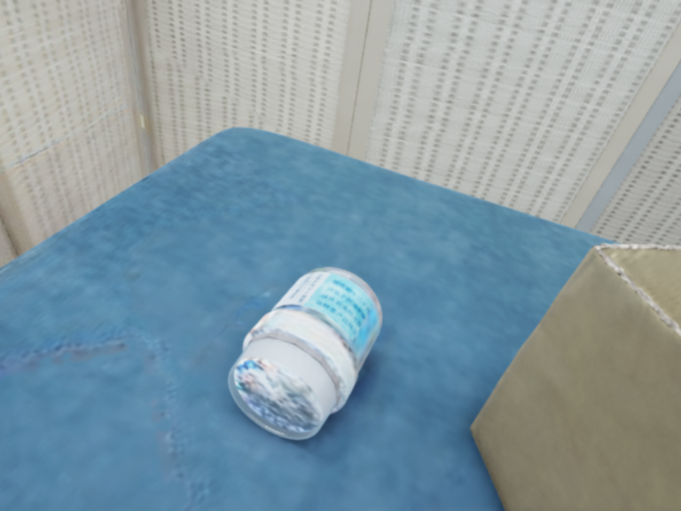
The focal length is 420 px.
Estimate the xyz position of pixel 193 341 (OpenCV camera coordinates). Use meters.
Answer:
(-0.100, 0.059, 0.289)

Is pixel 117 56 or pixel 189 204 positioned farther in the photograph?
pixel 117 56

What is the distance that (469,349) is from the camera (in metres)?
0.328

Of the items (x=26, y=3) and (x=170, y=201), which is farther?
(x=26, y=3)

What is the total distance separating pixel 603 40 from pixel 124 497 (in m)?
0.906

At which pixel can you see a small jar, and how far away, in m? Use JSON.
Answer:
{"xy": [321, 290], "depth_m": 0.252}

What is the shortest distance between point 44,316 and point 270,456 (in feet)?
0.588

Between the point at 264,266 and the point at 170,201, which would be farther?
the point at 170,201

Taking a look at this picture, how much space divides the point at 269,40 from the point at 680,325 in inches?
33.44

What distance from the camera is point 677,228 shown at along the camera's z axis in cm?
89.0

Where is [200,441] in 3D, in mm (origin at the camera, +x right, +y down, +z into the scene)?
(-79, 105, 239)

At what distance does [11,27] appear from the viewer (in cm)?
61.1

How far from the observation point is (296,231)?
40.7 cm

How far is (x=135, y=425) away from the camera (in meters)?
0.240

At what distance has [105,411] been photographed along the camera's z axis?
9.56 inches

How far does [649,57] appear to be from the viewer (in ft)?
2.355

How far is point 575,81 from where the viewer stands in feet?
2.494

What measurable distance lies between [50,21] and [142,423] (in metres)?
0.738
